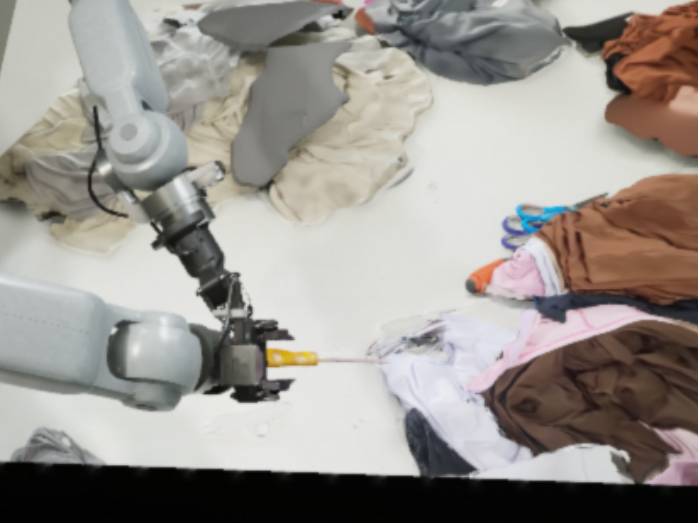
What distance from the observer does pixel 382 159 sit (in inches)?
98.37

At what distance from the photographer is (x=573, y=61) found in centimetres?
277.7

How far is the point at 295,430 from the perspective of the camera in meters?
2.168

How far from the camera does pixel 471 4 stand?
9.071 feet

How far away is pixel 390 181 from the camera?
252.5 cm

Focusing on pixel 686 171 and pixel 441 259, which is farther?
pixel 686 171

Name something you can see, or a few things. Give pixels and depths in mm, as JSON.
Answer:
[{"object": "yellow screwdriver", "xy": [290, 359], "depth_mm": 1924}, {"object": "pale lilac garment", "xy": [488, 439], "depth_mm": 2121}]

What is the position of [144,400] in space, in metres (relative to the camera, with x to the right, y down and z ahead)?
(-0.201, 0.137, 1.607)

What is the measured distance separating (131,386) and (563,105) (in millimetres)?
1289

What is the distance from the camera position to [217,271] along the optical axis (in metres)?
1.913

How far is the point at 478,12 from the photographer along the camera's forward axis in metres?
2.715

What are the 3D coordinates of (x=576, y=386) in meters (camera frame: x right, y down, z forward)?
(0.308, 0.170, 2.158)

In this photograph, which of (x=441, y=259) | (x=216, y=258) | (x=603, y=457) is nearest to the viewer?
(x=216, y=258)

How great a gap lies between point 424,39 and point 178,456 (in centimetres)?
93.3

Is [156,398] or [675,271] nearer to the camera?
[156,398]

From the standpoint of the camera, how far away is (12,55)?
2663mm

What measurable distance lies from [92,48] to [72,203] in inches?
19.01

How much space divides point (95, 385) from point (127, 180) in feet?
1.328
